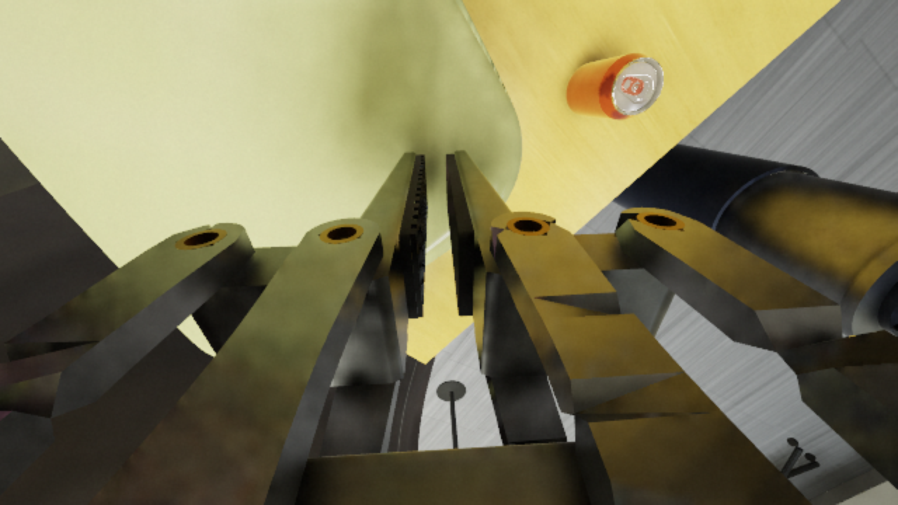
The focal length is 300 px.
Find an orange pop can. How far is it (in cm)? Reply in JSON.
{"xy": [634, 90], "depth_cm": 31.5}
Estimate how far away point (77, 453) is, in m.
0.40
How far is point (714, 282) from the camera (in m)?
0.03
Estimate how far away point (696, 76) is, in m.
0.41
